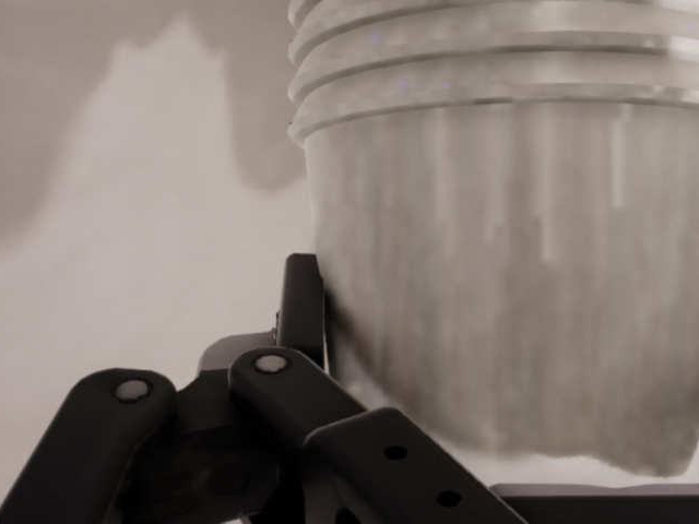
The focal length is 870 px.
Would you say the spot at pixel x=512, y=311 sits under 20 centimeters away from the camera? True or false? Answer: True.
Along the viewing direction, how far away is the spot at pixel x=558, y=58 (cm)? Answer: 12
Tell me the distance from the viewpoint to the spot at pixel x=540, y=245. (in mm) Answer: 122
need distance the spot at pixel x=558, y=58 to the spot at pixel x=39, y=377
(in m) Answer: 0.13
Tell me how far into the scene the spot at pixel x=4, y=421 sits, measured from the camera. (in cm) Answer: 18
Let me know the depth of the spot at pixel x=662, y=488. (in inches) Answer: 4
